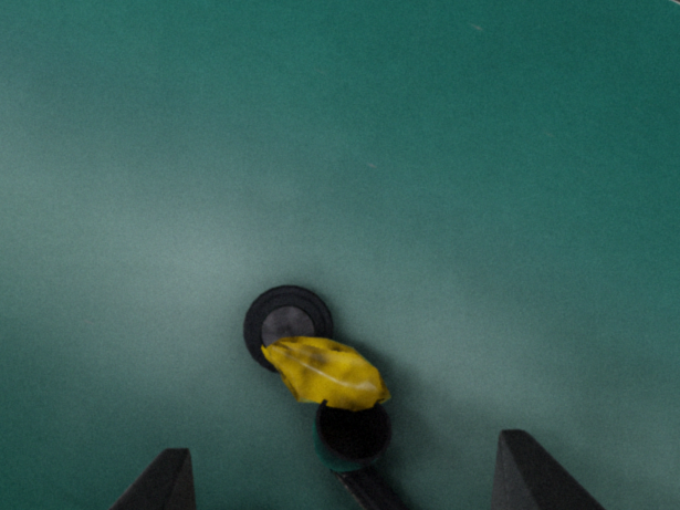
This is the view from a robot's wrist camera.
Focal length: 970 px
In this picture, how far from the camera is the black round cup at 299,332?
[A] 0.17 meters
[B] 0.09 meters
[A] 0.17 meters
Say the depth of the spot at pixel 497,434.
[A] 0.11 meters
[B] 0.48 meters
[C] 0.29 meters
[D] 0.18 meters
[D] 0.18 meters
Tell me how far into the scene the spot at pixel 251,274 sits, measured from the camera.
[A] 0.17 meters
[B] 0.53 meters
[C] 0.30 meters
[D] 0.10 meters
[A] 0.17 meters
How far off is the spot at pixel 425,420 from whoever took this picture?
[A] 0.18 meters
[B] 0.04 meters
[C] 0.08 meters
[A] 0.18 meters
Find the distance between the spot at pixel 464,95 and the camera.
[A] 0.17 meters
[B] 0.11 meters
[A] 0.17 meters
